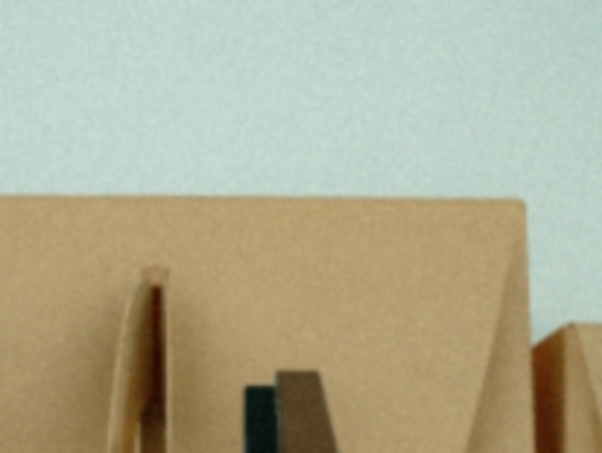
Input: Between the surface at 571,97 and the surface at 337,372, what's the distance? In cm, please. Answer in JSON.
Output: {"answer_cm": 11.7}
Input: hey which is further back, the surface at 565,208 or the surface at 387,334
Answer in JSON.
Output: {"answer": "surface at 565,208"}
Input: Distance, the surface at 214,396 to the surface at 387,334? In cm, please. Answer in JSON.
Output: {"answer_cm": 2.3}
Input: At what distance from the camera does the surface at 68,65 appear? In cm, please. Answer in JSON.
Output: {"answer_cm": 31.2}
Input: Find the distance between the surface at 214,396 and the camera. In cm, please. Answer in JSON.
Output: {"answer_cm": 21.3}
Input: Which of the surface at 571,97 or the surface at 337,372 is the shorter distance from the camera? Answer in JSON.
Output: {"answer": "surface at 337,372"}
